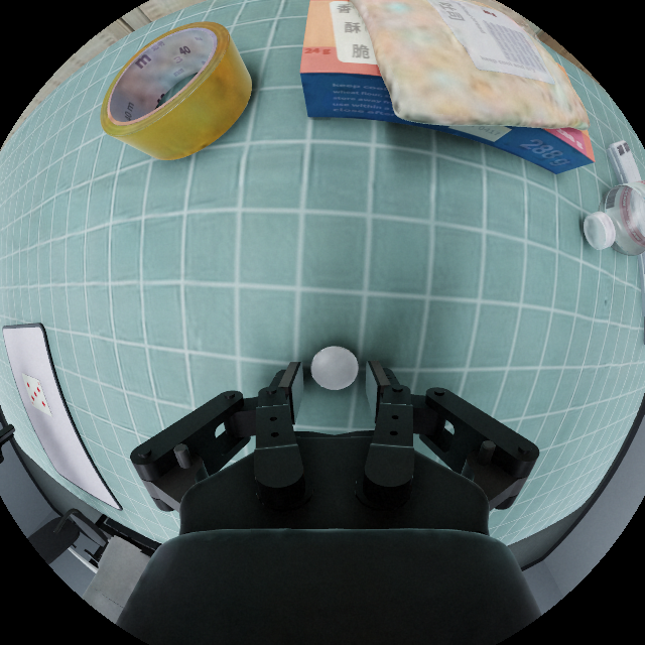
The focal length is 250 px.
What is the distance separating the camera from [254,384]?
15.9cm

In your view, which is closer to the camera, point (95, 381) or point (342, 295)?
point (342, 295)

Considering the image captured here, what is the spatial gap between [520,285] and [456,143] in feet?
0.348

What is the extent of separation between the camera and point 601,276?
12.9cm

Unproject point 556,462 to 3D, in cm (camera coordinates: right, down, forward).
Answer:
(28.2, 16.8, 17.5)

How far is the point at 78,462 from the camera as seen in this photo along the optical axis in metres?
0.205

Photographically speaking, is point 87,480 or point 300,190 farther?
point 87,480

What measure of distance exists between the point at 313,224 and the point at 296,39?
16.1 centimetres

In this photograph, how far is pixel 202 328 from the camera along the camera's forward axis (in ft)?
0.500

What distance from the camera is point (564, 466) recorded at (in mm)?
178

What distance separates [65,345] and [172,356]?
162 mm

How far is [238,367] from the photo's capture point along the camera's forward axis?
15.7 centimetres

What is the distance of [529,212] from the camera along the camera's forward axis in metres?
0.125

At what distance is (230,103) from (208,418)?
168 millimetres

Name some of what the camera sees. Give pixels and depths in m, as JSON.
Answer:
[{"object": "small round disc", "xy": [340, 367], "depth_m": 0.147}, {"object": "yellow tape roll", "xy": [174, 129], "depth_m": 0.093}, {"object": "white board", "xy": [40, 365], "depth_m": 0.171}]

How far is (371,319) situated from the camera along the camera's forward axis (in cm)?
14.7

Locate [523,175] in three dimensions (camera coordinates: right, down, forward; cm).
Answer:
(14.6, -10.6, 11.9)
